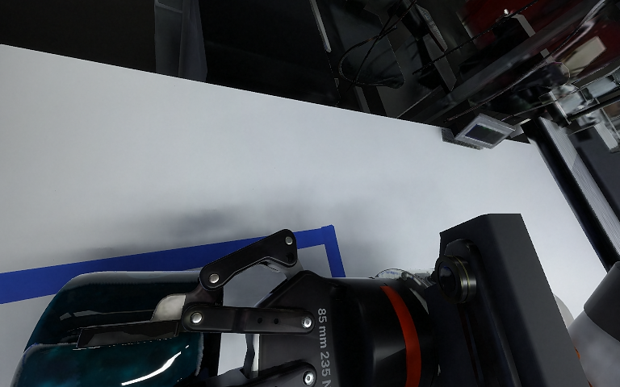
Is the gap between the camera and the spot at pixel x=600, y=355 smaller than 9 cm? nope
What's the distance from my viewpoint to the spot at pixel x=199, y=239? roughly 27.3 cm
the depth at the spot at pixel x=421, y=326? roughly 14.3 cm
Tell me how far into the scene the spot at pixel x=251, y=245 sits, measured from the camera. roughly 14.1 cm
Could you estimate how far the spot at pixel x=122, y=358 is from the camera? roughly 10.5 cm
